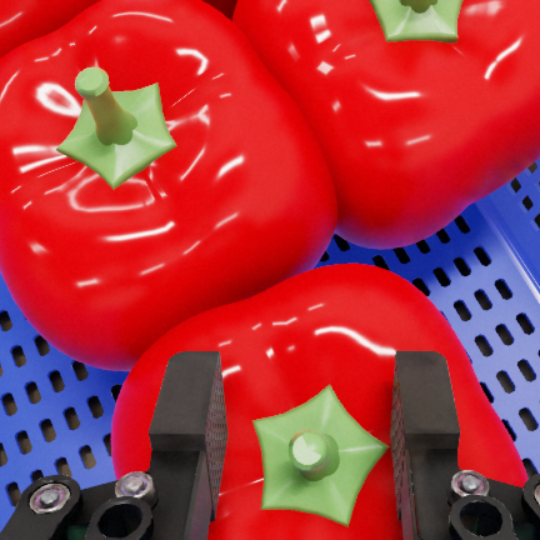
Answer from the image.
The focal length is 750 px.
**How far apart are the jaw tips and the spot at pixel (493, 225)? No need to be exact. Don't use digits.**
Five inches

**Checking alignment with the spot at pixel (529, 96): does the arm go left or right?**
Right

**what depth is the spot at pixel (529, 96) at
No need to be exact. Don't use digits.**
Six inches

